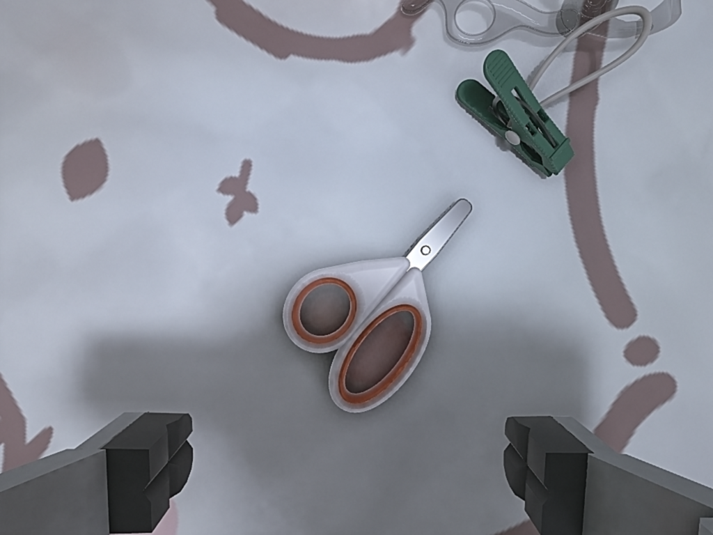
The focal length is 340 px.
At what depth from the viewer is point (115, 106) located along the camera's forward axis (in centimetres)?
13.5

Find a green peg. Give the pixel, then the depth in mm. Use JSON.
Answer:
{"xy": [549, 143], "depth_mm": 128}

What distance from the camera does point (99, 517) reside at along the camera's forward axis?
0.212 feet

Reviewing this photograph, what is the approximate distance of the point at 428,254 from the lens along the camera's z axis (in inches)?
5.33

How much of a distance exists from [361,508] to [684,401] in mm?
138

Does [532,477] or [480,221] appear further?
[480,221]

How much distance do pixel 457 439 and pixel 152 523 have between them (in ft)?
0.36

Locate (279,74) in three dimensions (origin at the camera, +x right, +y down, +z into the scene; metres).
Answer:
(-0.032, -0.080, 0.139)

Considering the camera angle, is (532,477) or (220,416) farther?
(220,416)

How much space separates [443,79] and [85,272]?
170mm

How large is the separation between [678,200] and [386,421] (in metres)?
0.15

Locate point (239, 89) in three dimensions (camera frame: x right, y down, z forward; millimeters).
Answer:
(-48, -73, 138)

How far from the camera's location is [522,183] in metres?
0.14

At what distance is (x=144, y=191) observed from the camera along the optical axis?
5.46 inches

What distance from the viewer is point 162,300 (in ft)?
0.46

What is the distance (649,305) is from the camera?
13.8 centimetres

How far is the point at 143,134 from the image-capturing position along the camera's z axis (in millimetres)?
137
